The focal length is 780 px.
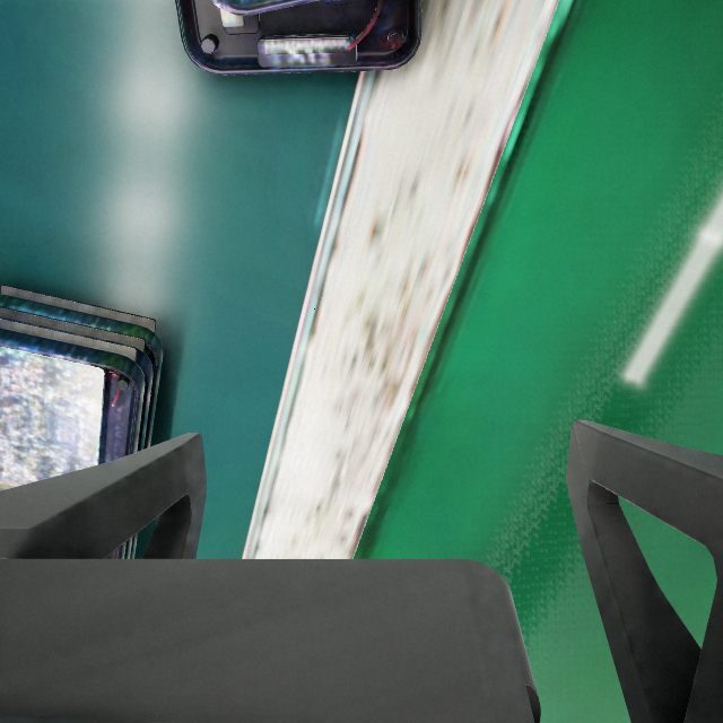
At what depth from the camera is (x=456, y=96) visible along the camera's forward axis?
0.19 metres

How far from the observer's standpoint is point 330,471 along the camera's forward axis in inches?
10.48

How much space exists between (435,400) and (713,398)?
89 mm

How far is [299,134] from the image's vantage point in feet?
0.66

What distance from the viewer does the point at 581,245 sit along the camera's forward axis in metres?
0.22

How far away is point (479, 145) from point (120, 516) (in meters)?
0.14

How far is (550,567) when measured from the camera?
0.977ft

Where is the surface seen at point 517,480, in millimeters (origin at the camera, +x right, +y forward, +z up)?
(55, 272, -42)

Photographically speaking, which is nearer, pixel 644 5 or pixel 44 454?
pixel 644 5

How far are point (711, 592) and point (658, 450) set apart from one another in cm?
22.0

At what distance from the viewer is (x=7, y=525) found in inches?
3.36

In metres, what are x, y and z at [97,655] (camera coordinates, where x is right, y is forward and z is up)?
(-0.024, 0.072, -0.027)

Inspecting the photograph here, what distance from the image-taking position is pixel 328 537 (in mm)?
285

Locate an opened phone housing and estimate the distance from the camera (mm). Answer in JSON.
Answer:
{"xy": [63, 305], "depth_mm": 231}

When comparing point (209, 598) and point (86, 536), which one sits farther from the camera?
point (86, 536)

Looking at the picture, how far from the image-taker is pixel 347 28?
0.591 feet

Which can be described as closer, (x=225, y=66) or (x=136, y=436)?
(x=225, y=66)

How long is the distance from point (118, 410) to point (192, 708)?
17.0 centimetres
